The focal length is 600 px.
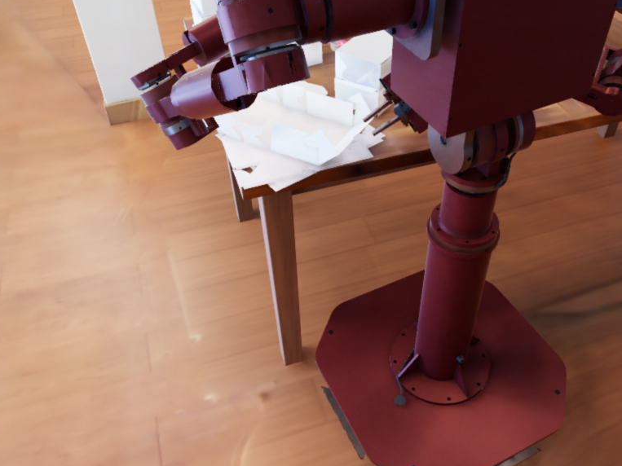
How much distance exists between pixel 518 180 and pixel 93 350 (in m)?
1.679

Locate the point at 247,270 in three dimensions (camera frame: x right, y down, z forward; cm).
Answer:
(-21.8, 12.7, 208.7)

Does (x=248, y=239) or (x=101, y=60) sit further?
(x=101, y=60)

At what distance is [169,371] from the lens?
181.2 cm

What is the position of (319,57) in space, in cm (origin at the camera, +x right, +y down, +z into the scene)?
(2.4, -46.5, 156.7)

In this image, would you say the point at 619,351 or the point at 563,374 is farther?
the point at 619,351

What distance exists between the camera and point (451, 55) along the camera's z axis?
0.792 metres

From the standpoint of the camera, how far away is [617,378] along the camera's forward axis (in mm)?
1717

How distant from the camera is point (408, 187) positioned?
93.11 inches

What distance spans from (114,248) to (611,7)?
1.808m

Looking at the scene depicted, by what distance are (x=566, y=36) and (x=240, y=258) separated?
147.1cm

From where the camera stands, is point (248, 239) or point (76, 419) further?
point (248, 239)

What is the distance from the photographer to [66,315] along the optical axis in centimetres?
198.0

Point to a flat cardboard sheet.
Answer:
(242,154)

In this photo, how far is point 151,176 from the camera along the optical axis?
2480 mm

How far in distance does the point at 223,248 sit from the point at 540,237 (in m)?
1.146

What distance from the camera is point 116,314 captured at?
197.5 centimetres

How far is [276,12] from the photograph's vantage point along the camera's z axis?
679mm
